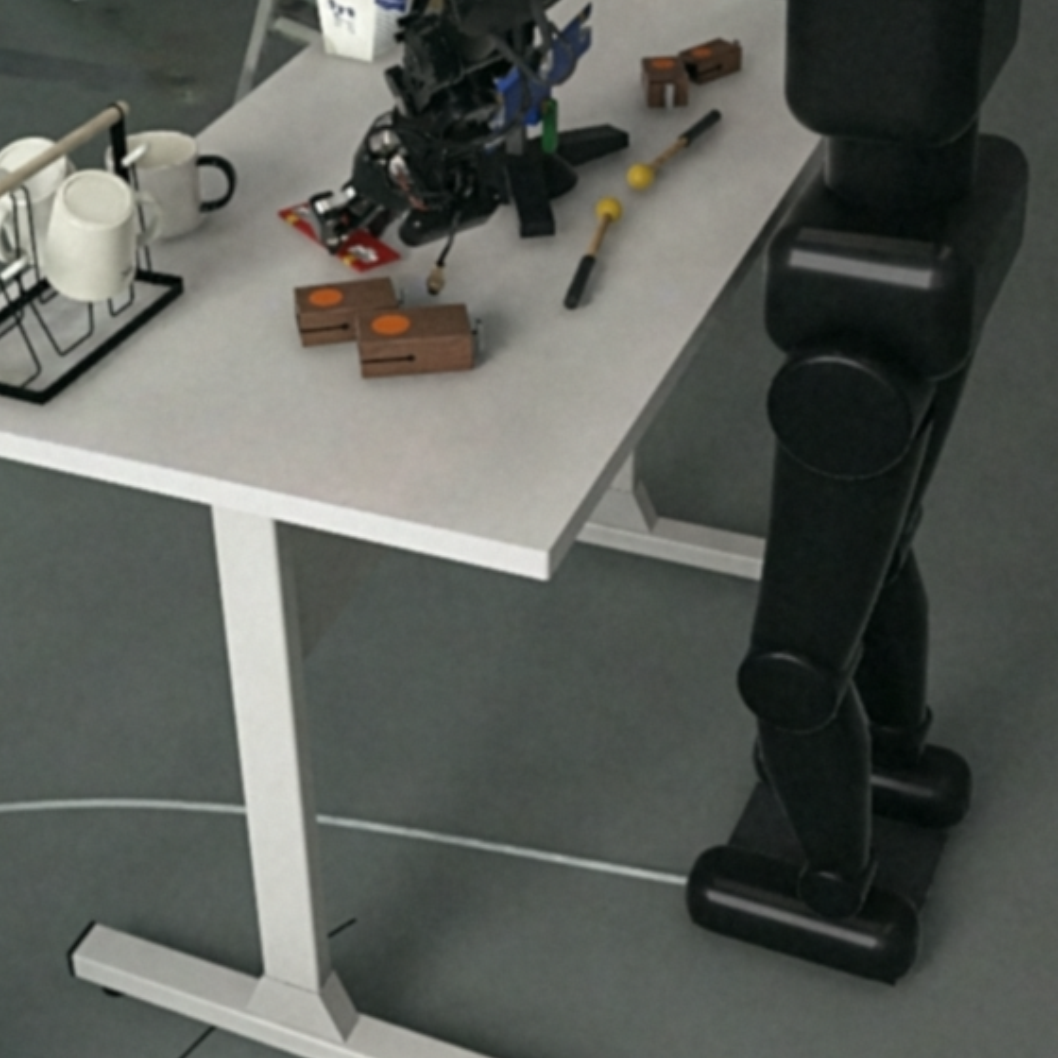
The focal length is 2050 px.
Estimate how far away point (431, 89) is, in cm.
155.9
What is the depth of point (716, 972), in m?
2.078
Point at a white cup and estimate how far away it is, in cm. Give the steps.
Position in the image: (102, 214)
Edges: (67, 296), (123, 179)
Apparent size = sqrt((123 - 67)**2 + (296 - 179)**2) = 130 px
Actual size ~ 11.1 cm
Depth = focal length * actual size / apparent size = 2050 * 11.1 / 130 = 175.0 cm
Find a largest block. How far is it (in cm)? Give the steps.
Position in the image: (414, 333)
Edges: (357, 345), (483, 335)
Apparent size = sqrt((483 - 357)**2 + (345 - 335)**2) = 126 px
Actual size ~ 10.8 cm
Depth = focal length * actual size / apparent size = 2050 * 10.8 / 126 = 175.7 cm
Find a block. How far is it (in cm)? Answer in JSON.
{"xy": [329, 303], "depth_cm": 172.4}
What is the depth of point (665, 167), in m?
1.976
